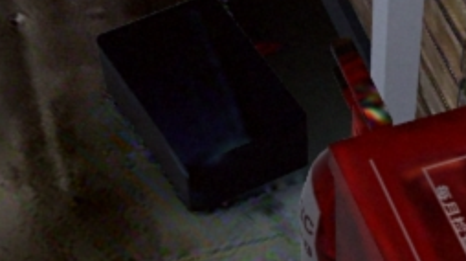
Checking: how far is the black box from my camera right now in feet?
4.7 ft
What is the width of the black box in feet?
0.6 ft
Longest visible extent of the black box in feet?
0.9 ft
